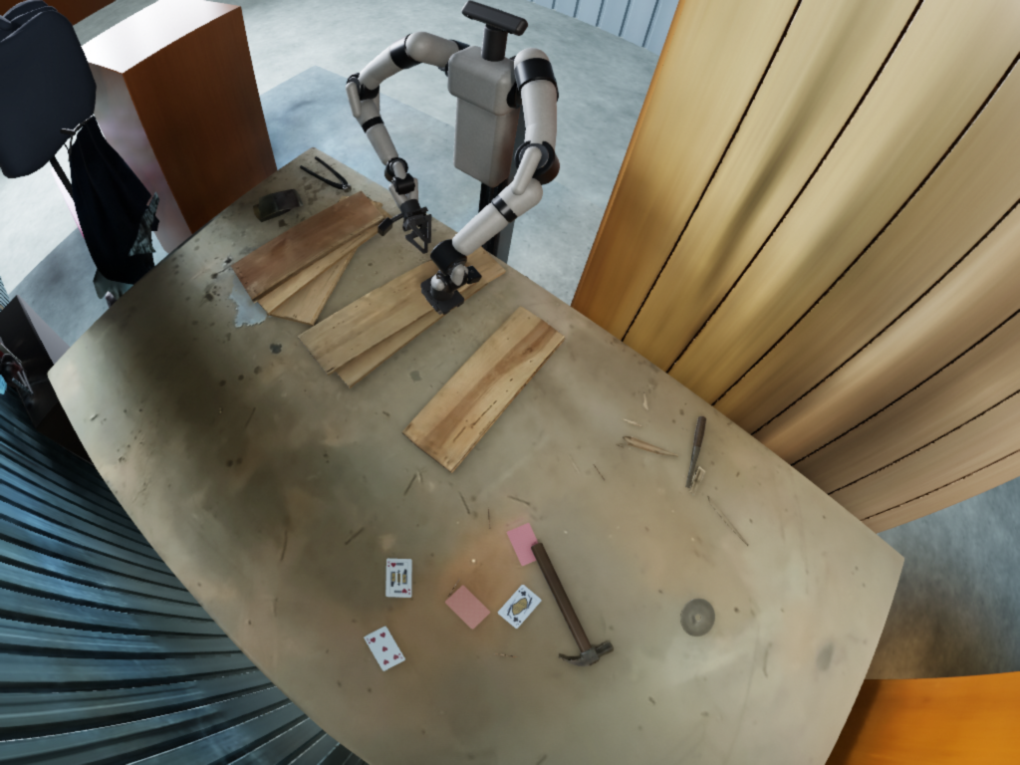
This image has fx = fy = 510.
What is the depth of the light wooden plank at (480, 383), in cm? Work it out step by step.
Physical span ≈ 15.7 cm
Edge pixels: (461, 367), (508, 406)
Span in pixels = √((508 − 461)² + (406 − 367)²) = 61 px
Depth = focal length × physical span ÷ span in pixels = 510 × 15.7 ÷ 61 = 131.3 cm
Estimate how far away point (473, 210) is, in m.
2.621
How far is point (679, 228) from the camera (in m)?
1.004
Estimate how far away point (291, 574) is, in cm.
102.3
